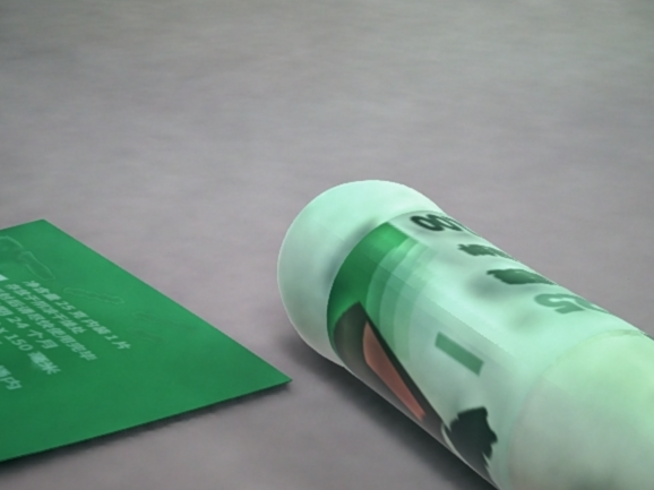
camera-to-green flat packet at 36,311 distance	39.4 centimeters
distance from camera to the surface at 401,128	53.1 centimeters
measured depth of the surface at 340,248	37.3 centimeters
closer to viewer the surface at 437,294 vs the surface at 135,165	the surface at 437,294
true distance the surface at 135,165 to the green flat packet at 36,311	10.4 centimeters
more distant of the surface at 585,438 / the surface at 216,28	the surface at 216,28
the surface at 515,311 z distance from camera	33.6 centimeters
